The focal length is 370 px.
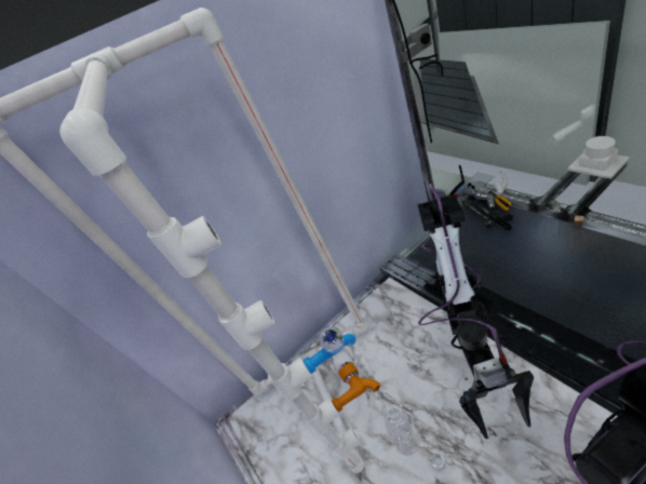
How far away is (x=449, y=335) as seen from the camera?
41.46 inches

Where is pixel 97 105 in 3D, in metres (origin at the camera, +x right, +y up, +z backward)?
(-0.227, 0.137, -0.413)

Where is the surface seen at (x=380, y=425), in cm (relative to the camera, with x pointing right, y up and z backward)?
(15.2, -47.8, -93.2)

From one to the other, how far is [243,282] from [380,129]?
0.621 meters

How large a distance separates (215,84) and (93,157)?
57.8 cm

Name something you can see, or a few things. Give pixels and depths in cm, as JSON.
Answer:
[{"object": "clear bottle", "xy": [404, 441], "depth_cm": 79.2}]

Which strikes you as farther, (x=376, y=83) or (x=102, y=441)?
(x=376, y=83)

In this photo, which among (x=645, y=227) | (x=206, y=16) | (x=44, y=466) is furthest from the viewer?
(x=645, y=227)

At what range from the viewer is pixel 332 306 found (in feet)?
4.275

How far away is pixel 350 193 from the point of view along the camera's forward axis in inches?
46.63

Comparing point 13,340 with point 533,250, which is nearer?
point 13,340

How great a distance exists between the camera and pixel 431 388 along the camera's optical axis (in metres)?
0.954

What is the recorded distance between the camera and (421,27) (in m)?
1.139

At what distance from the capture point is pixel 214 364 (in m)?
1.098

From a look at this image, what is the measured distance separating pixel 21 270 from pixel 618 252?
4.893ft

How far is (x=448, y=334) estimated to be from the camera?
3.468 ft

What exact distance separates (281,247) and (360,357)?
407 mm

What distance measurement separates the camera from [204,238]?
42.2cm
